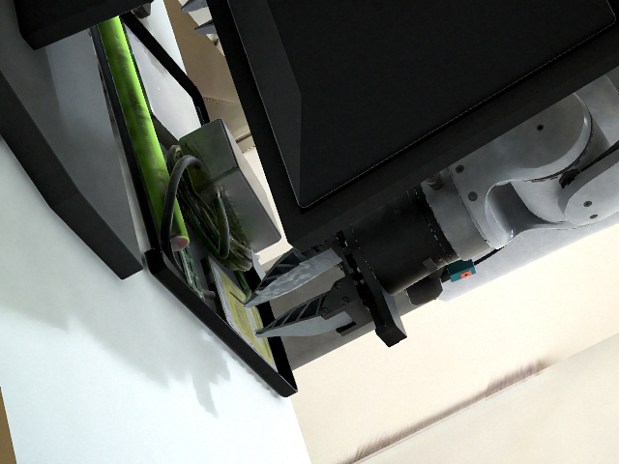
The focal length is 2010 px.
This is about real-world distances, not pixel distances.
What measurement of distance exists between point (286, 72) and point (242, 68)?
7.1 centimetres

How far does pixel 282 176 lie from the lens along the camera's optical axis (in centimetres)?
129.4

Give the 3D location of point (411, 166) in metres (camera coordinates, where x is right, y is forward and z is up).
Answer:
(0.063, 1.245, 0.040)

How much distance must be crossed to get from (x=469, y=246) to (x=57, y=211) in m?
0.320

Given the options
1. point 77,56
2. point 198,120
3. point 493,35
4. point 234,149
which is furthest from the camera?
point 198,120

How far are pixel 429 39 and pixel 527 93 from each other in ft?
0.233

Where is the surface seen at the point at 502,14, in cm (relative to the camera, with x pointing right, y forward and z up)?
(11.8, 123.1, 13.4)

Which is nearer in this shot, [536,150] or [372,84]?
[372,84]

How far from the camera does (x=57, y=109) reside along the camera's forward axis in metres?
1.334

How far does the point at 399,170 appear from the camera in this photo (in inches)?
49.13

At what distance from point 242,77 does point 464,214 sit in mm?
203

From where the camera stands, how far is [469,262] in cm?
153.4

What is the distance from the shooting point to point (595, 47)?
1.214 m

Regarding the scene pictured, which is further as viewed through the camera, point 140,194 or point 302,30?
point 140,194

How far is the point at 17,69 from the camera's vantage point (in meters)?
1.295

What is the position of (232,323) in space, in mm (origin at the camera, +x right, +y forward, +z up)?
(-59, 1548, -71)

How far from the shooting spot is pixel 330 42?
127.8cm

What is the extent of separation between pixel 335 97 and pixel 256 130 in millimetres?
81

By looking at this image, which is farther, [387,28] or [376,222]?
[376,222]

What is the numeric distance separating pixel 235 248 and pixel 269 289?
0.110 meters

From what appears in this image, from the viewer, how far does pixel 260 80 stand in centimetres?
132.8

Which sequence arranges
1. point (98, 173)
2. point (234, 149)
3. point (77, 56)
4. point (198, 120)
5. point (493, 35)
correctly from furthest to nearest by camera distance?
1. point (198, 120)
2. point (234, 149)
3. point (77, 56)
4. point (98, 173)
5. point (493, 35)

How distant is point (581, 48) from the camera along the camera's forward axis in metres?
1.219
